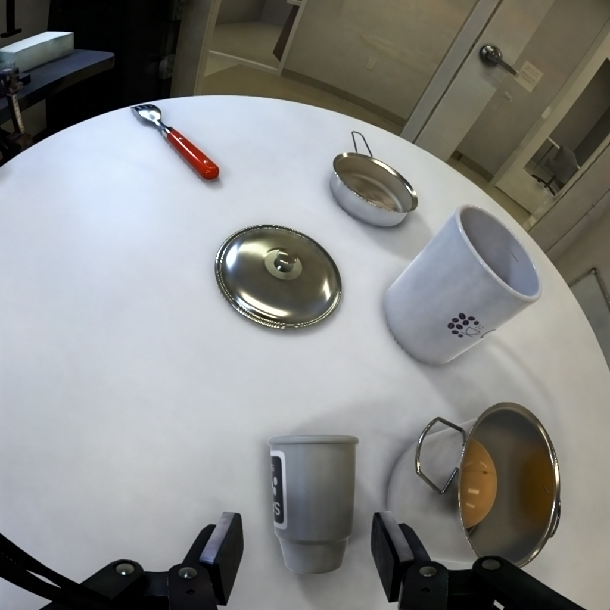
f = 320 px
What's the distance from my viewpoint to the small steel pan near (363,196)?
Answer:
Around 326 mm.
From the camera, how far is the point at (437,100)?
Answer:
Around 1020 mm.
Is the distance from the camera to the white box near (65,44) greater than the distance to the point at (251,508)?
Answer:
Yes.
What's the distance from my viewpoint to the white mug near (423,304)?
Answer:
Around 202 mm.
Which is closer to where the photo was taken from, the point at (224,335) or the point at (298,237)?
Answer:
The point at (224,335).
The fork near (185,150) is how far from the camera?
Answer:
Around 263 mm.
